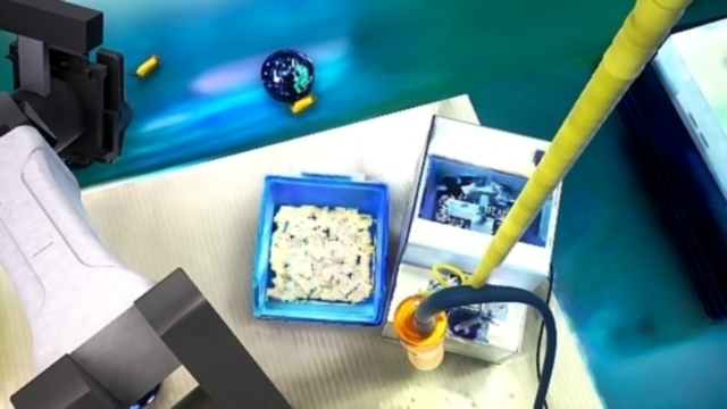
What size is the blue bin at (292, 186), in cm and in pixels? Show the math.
Real size ~ 14.0 cm
Edge pixels: (317, 323), (326, 171)
Apparent size = sqrt((326 - 317)**2 + (323 - 171)**2) = 152 px
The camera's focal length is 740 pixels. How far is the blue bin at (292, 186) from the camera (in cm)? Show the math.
Depth = focal length * real size / apparent size = 740 * 14.0 / 152 = 68.2 cm
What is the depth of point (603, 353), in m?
0.712
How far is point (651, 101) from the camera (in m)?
0.761
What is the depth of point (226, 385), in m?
0.341
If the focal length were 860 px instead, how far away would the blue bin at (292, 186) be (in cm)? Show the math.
Depth = focal length * real size / apparent size = 860 * 14.0 / 152 = 79.2 cm
